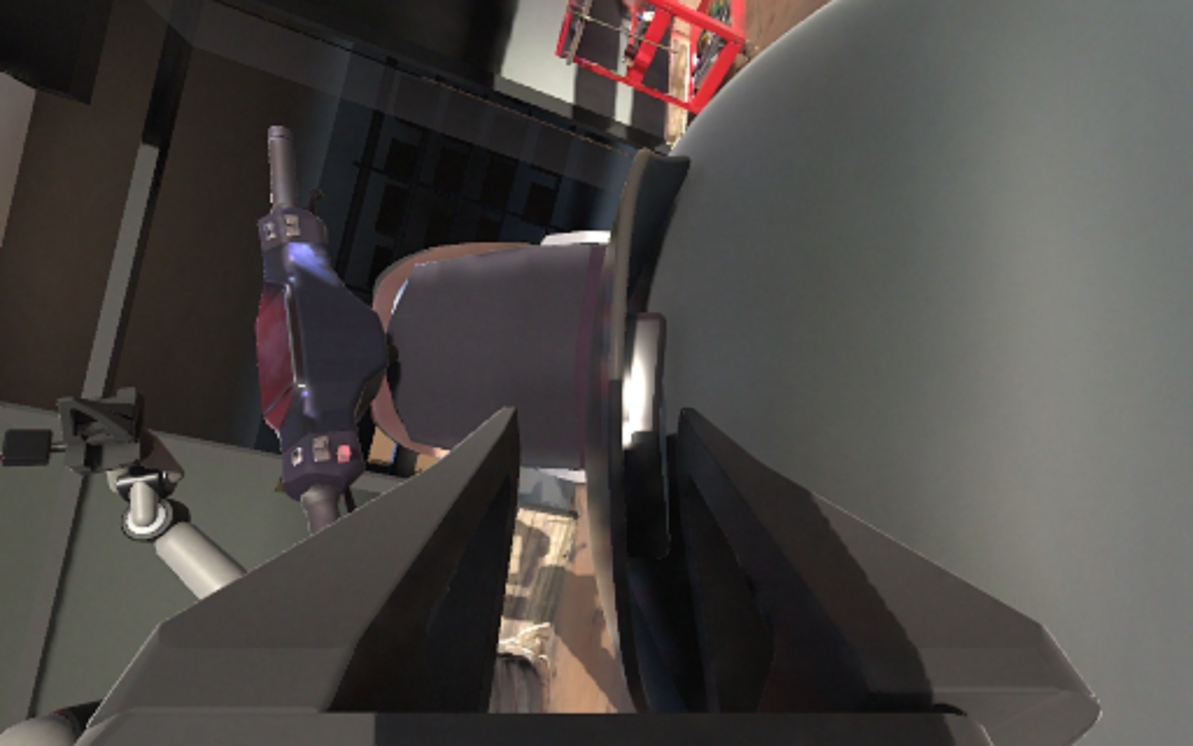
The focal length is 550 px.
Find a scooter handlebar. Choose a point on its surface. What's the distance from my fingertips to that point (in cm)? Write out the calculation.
Where the fingertips would meet: at (598, 430), depth ≈ 12.2 cm
Scooter handlebar: at (299, 367), depth ≈ 69.0 cm
Ahead = object depth − fingertip depth = 69.0 − 12.2 = 56.8 cm
Right of the fingertips ≈ -37.3 cm
Down from the fingertips ≈ -2.0 cm
Total distance = √(ahead² + right² + down²) = √(56.8² + (-37.3)² + (-2.0)²) = 68.0 cm
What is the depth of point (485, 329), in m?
0.807
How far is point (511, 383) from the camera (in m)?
0.814
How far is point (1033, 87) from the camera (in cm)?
9.3
